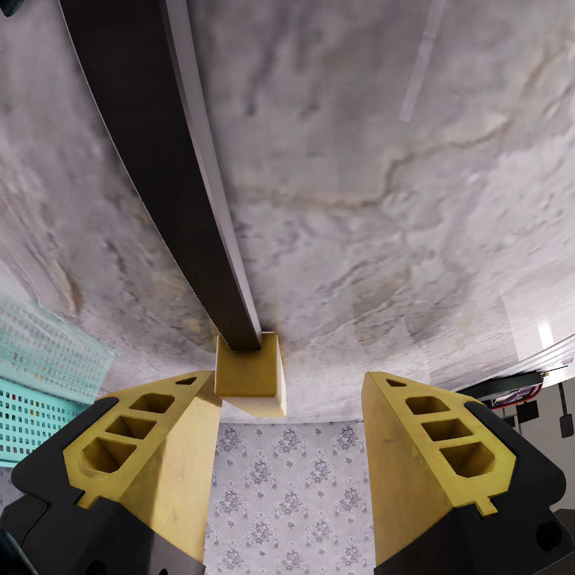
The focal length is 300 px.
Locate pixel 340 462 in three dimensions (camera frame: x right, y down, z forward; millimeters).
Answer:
(102, 341, 507)

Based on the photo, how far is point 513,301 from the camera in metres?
0.058

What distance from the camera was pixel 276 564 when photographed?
0.399m

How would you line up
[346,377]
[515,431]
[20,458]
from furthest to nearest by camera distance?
[20,458] → [346,377] → [515,431]

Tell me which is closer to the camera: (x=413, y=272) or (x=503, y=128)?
(x=503, y=128)

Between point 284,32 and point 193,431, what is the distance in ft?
0.264

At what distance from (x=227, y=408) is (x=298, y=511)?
39.7 centimetres

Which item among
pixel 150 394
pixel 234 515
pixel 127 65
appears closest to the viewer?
pixel 127 65

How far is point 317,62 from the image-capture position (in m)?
0.019

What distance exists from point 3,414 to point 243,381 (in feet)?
1.323

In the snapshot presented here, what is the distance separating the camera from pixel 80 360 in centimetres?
10.5

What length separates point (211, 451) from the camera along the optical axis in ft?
0.267

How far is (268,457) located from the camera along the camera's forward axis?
0.511 meters

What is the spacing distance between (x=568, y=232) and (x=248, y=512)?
2.036 feet

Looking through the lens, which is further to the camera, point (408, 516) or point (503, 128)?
point (408, 516)

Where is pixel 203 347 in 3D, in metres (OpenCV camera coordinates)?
(-0.024, 0.017, 0.081)

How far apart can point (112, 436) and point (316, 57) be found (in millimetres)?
70

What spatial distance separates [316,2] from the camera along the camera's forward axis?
0.046 ft

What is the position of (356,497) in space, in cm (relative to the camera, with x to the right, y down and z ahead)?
(13.1, 41.0, 47.0)

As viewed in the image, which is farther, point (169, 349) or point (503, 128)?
point (169, 349)

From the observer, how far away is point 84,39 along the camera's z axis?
11mm

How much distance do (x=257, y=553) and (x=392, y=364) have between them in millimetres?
579

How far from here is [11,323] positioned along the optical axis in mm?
68
